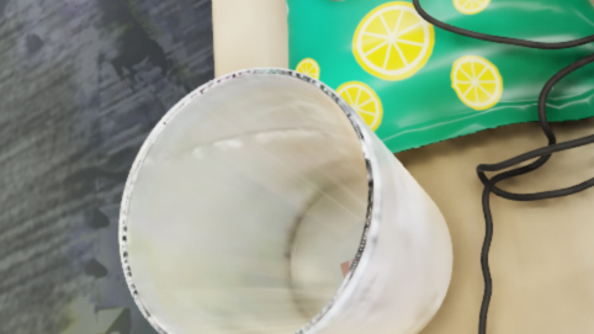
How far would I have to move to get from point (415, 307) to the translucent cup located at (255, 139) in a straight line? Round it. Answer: 9 cm
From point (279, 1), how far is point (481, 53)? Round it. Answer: 14 cm
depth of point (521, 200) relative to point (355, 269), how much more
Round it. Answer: 10 cm
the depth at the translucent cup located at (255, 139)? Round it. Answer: 28 cm
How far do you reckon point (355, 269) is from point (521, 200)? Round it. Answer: 13 cm
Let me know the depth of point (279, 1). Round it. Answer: 41 cm
